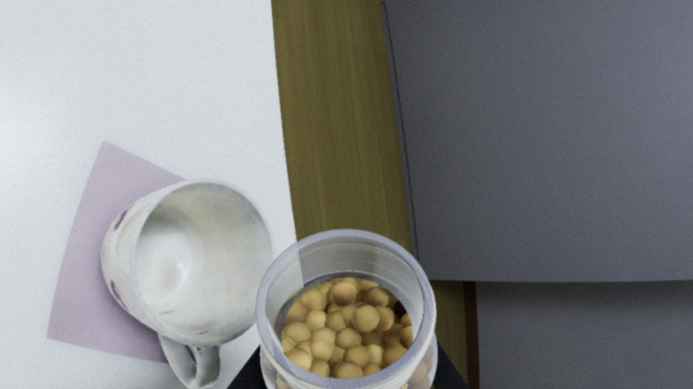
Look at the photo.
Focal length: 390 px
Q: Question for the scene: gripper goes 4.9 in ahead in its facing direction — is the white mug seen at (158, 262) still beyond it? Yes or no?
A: no
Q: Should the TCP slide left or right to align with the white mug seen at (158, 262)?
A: My answer: left.
